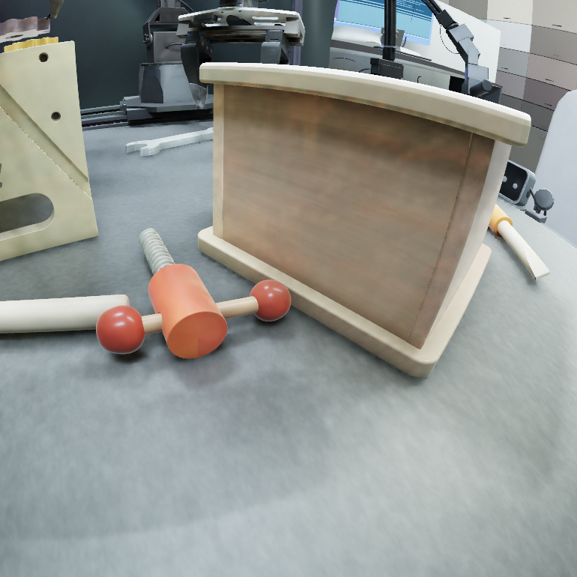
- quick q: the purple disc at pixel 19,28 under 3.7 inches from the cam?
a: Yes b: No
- b
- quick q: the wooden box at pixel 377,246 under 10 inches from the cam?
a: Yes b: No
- a
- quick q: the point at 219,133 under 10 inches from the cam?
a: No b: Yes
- b
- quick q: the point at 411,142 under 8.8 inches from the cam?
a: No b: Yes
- b
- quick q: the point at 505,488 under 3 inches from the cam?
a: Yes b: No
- b
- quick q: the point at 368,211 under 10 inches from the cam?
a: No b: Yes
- b
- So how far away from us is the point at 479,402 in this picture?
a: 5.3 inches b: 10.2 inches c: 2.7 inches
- a
